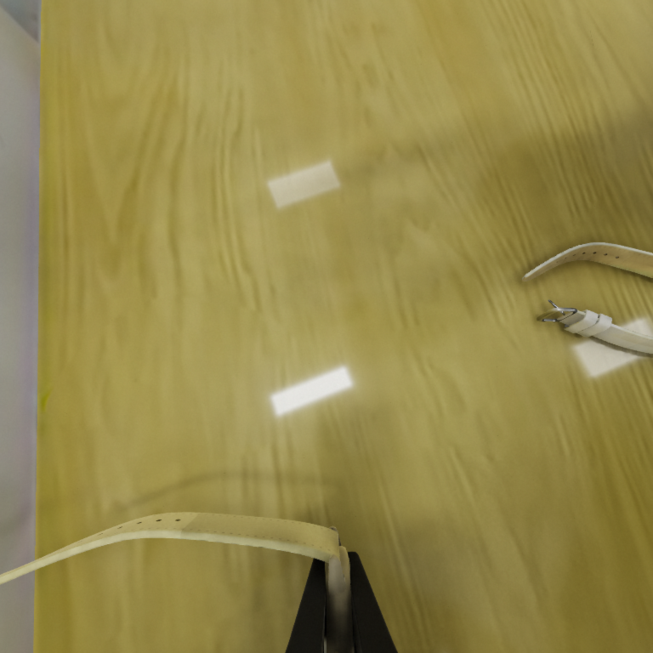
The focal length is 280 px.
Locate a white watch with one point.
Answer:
[579, 322]

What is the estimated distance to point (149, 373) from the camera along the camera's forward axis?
0.158 meters

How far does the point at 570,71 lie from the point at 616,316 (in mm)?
180

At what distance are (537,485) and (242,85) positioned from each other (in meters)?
0.308

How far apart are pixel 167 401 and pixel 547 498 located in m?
0.206

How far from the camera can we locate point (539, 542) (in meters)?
0.140

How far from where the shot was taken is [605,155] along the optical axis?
187 mm

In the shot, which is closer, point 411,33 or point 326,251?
point 326,251

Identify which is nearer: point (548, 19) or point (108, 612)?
point (108, 612)

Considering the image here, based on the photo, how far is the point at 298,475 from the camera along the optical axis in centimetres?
14.7

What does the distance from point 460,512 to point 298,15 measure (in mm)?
347

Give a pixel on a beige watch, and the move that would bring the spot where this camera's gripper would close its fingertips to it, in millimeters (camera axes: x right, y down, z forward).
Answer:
(249,528), offset (-28, -17, -7)

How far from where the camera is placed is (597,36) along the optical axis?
8.19 inches

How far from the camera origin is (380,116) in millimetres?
194

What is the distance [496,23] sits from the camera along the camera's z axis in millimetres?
211

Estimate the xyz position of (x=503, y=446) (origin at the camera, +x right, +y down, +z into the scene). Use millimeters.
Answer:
(94, 64, 150)

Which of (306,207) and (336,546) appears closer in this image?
(336,546)

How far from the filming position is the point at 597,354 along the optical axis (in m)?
0.160

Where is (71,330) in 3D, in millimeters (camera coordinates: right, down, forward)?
(-147, 2, 163)
